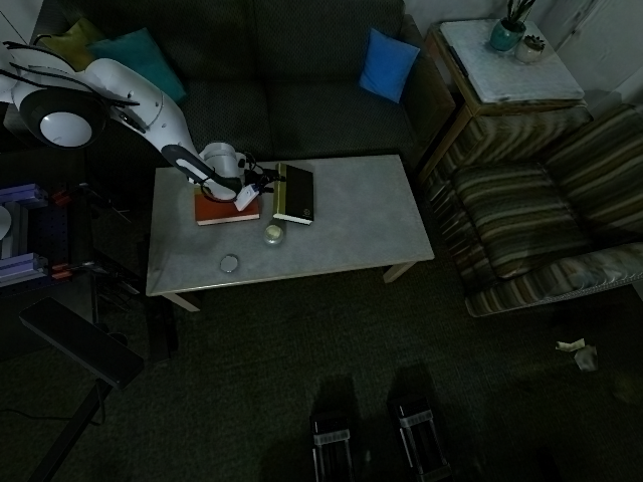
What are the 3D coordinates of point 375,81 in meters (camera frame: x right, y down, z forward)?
(0.293, -0.868, 1.506)

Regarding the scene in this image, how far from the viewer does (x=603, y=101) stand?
1.518 metres

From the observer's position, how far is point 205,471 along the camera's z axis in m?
1.133

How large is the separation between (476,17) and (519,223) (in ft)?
4.419

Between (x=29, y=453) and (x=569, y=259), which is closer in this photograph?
(x=569, y=259)

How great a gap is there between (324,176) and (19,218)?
98.7 centimetres

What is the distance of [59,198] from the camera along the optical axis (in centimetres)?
75.0

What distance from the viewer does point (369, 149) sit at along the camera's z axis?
1.462 metres

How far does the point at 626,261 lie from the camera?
103.4 centimetres

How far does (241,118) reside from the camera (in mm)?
1410

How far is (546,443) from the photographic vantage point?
1.319m

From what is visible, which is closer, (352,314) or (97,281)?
(97,281)

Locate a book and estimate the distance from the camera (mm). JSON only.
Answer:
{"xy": [299, 204], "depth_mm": 1114}

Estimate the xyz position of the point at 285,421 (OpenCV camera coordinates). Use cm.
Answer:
(-16.0, 80.7, 123.6)

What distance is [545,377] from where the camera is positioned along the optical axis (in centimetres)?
144.6

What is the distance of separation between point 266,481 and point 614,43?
8.807ft

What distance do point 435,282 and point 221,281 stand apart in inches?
46.51

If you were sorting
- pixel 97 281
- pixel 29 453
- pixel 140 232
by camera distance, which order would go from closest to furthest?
pixel 97 281 → pixel 29 453 → pixel 140 232
